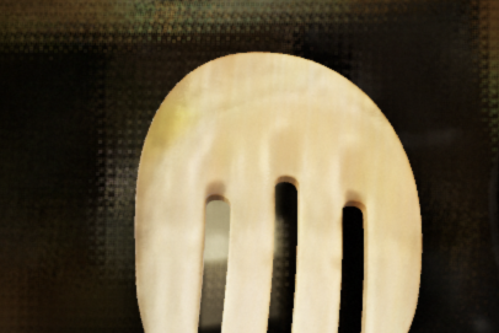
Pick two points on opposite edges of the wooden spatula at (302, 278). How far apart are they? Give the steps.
Physical span ~ 5.9 cm
Edges: (136, 278), (420, 278)
Span in pixels = 420 - 136 = 284 px
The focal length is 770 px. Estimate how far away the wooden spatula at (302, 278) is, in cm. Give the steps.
Depth = focal length * physical span / span in pixels = 770 * 5.9 / 284 = 16.0 cm
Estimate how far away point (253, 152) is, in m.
0.166
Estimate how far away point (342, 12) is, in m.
0.199
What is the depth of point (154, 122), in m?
0.166
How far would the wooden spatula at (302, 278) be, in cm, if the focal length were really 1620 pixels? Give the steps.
Depth = focal length * physical span / span in pixels = 1620 * 5.9 / 284 = 33.7 cm
